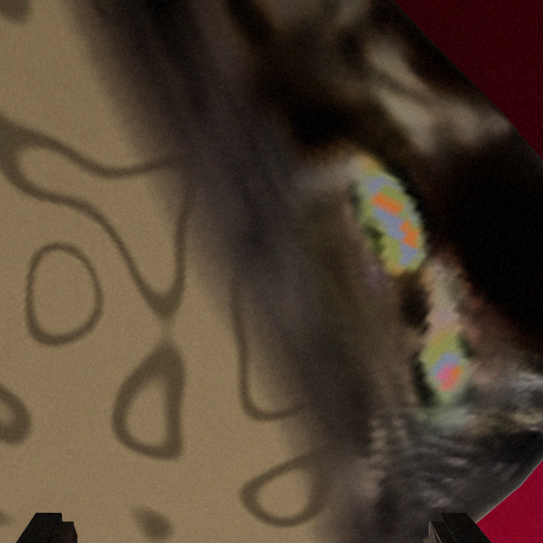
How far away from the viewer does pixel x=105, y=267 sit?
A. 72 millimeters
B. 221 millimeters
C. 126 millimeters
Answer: B
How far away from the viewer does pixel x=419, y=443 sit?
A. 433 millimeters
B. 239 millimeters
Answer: B
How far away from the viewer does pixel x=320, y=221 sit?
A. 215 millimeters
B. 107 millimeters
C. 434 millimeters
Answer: A
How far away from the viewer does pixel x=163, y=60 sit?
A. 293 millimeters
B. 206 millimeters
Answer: B
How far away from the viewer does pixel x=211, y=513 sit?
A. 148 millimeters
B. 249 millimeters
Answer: B
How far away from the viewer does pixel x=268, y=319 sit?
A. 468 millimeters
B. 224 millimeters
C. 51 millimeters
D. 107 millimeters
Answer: B
